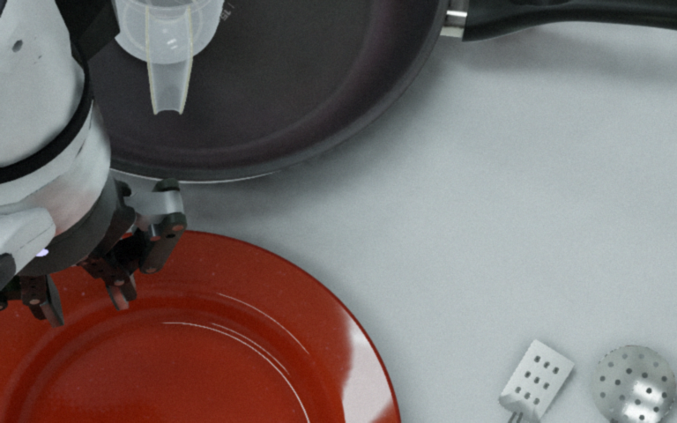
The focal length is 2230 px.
Looking through the camera, the small steel skimmer located at column 630, row 389 is about 130 cm away.
In this photo, of the small slotted turner located at column 538, row 391 and the point at column 51, row 270, the more distant one is the small slotted turner located at column 538, row 391.
distance from the small slotted turner located at column 538, row 391 to the small steel skimmer located at column 630, row 389 is roughly 5 cm
Going straight from the point at column 246, row 22 to the point at column 51, row 270 covers 37 cm.
